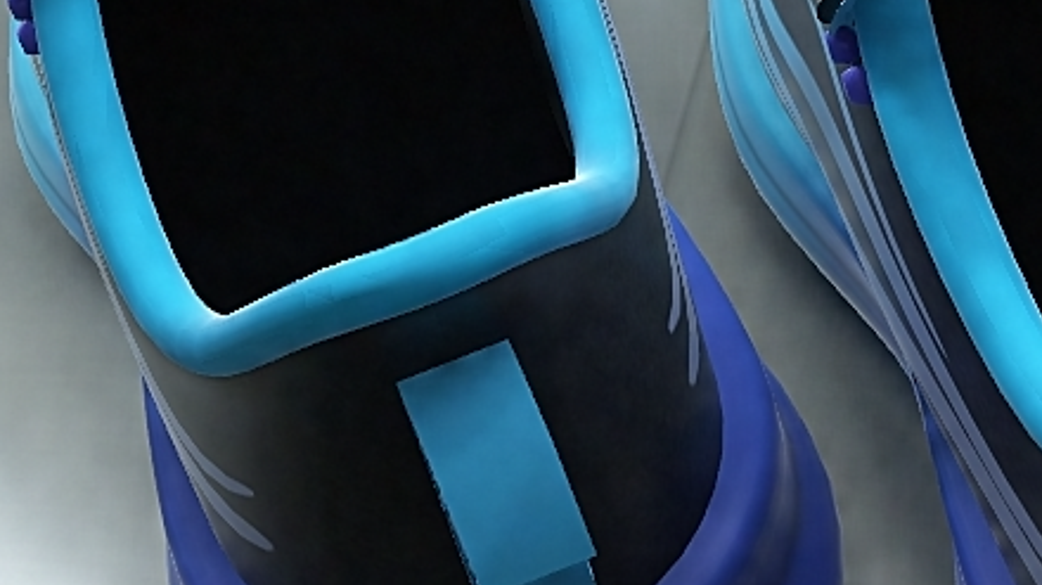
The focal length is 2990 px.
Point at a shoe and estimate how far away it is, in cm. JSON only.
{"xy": [356, 95], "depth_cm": 49.1}
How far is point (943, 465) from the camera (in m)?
0.40
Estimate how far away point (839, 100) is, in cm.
38.8
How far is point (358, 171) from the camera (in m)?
0.48
